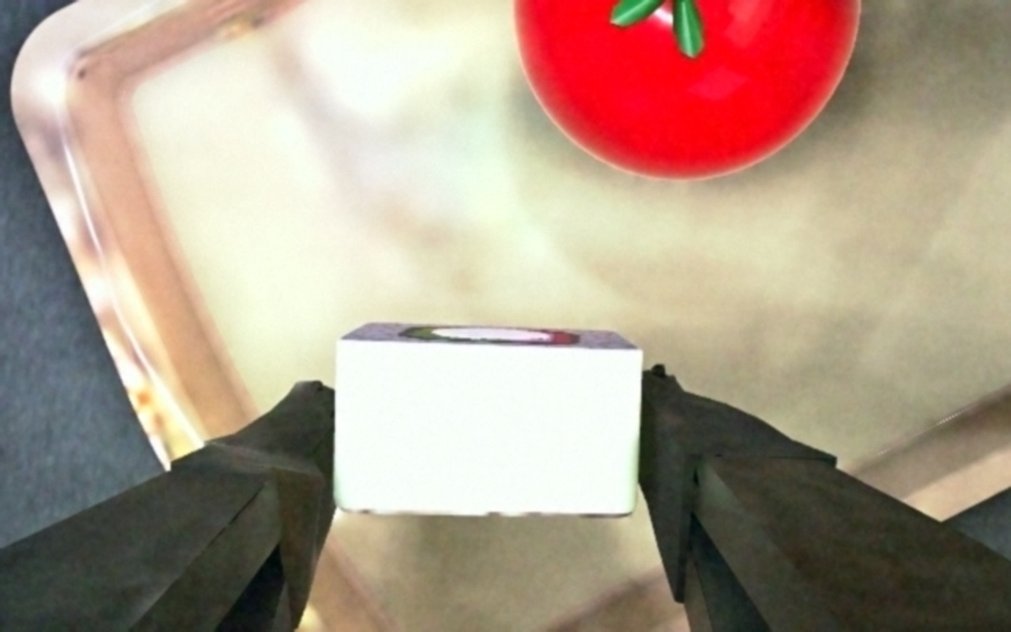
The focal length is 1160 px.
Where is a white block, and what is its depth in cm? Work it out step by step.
Location: (531, 417)
Edges: (335, 416), (639, 427)
Size in the image = √((639 - 335)² + (427 - 416)²) = 304 px
Real size ≈ 3.6 cm
Distance = focal length · real size / size in the image = 1160 · 3.6 / 304 = 13.7 cm
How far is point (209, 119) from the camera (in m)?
0.20
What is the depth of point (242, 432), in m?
0.15
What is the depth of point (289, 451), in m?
0.14
